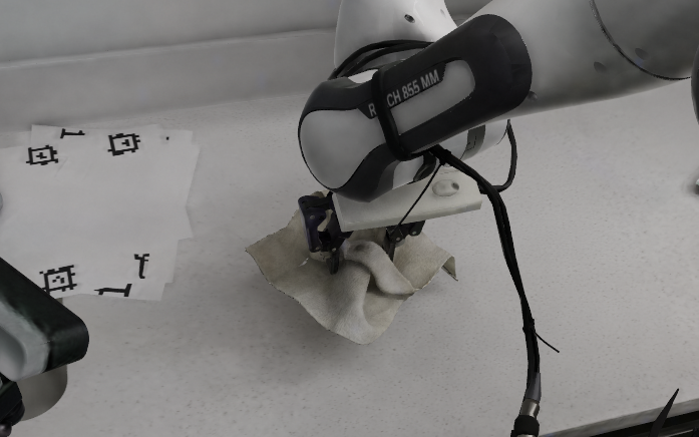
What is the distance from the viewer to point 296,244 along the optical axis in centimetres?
104.7

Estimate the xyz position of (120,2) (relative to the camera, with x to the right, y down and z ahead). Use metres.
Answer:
(-0.289, -0.275, 1.210)

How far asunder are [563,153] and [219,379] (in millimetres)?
587

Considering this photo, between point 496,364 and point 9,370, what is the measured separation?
608 millimetres

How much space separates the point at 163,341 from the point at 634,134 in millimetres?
729

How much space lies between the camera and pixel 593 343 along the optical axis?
105.6 centimetres

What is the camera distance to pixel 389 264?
99.3 cm

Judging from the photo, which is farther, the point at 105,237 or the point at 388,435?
the point at 105,237

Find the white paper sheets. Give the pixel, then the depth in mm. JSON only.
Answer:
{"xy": [66, 239], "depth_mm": 1147}

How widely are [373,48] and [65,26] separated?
0.602 meters

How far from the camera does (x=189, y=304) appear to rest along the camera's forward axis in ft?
3.551

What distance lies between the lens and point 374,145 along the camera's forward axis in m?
0.673

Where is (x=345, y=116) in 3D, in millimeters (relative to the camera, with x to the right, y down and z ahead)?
(-3, -75, 686)

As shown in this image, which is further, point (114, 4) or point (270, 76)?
point (270, 76)

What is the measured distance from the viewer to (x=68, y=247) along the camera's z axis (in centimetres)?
113.7

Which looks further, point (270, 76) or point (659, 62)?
point (270, 76)

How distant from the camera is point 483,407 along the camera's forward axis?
3.250ft

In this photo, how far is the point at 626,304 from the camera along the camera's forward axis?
1.099 meters
